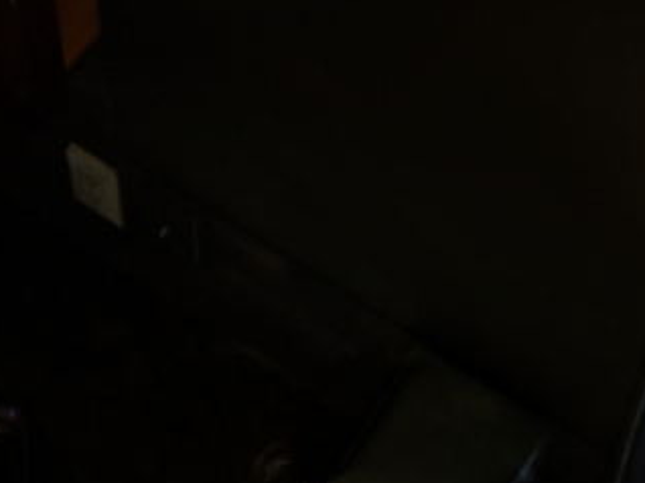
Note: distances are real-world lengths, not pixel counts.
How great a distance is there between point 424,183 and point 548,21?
38.2 cm

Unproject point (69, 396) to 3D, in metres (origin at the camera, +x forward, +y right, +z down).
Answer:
(2.790, -0.304, 0.187)

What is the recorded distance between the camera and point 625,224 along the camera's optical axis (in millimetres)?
2062

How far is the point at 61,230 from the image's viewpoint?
9.513 feet

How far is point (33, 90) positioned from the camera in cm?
229.8

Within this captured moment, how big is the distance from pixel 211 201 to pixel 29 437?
0.329 meters

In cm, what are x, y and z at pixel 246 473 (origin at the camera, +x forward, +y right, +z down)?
(274.3, -9.0, 27.6)

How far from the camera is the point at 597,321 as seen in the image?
223.8 cm

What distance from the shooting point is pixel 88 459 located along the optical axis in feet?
9.023

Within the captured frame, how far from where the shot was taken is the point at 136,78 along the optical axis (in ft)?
8.027

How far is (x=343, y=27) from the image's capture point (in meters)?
2.099

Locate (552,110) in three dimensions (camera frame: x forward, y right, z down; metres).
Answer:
(1.989, 0.202, -0.114)

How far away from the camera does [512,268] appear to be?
226.2 cm

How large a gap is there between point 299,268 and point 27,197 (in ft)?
1.590

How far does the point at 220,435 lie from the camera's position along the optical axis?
9.077 ft
